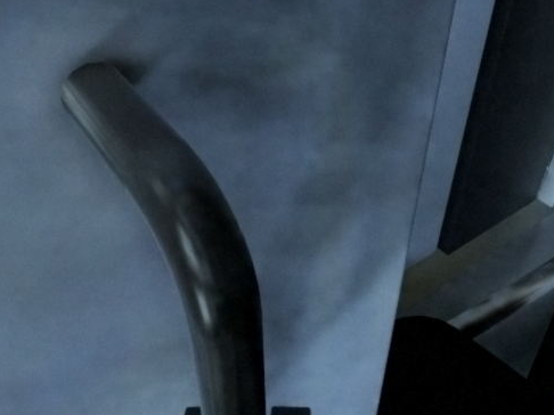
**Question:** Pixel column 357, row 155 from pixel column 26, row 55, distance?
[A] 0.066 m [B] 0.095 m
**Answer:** [A] 0.066 m

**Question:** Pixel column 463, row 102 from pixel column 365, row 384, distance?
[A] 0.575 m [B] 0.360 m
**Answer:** [B] 0.360 m

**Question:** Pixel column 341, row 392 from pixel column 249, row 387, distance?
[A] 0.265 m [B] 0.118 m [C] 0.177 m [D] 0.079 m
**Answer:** [B] 0.118 m

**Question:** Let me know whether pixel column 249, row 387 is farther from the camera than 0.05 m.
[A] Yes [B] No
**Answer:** [A] Yes

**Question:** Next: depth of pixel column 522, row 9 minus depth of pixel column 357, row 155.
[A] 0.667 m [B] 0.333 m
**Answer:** [B] 0.333 m

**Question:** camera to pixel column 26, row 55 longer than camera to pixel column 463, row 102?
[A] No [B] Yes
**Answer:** [A] No

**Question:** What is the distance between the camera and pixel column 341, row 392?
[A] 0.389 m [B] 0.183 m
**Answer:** [B] 0.183 m

